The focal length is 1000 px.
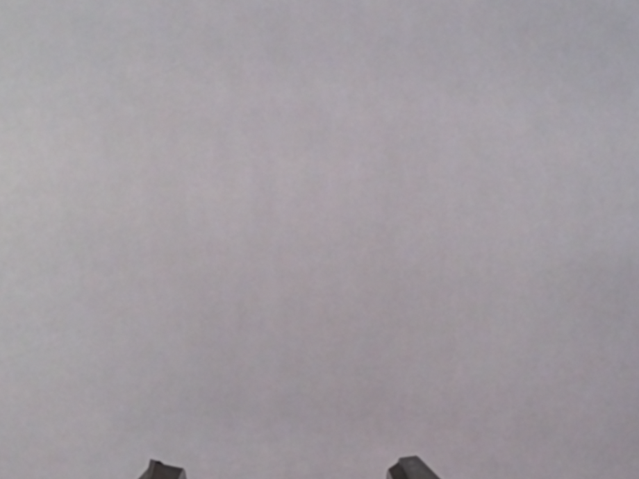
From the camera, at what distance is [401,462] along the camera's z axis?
0.456ft

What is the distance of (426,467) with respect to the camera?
13.5 cm

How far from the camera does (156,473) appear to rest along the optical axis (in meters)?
0.14

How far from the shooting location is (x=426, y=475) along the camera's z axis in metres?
0.13
